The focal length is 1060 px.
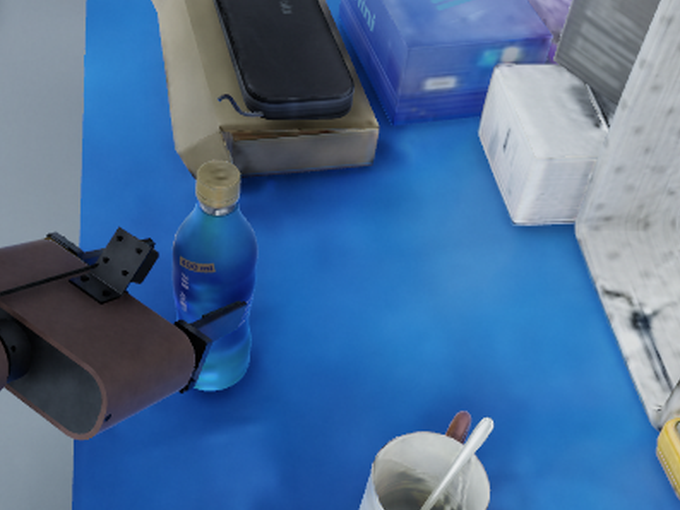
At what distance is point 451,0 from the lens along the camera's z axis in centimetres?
109.9

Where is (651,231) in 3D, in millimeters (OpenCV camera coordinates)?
(304, -22, 1008)

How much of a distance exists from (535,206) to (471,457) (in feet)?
1.126

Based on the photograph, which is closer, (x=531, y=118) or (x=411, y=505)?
(x=411, y=505)

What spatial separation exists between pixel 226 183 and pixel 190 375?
5.15 inches

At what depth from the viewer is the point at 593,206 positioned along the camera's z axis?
990 mm

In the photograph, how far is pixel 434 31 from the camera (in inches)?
41.63

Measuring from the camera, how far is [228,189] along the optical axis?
712 millimetres

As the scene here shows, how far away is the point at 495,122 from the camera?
3.457 feet

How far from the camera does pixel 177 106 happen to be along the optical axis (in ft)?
3.390

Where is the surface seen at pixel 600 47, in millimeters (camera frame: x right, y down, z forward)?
(254, -204, 1012)

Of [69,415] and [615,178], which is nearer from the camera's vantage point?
[69,415]

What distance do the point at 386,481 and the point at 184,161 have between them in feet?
1.243

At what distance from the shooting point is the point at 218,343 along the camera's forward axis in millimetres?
810

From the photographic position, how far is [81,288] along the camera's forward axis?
2.167 ft

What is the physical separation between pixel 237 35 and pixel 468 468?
1.694ft

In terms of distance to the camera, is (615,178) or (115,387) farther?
(615,178)
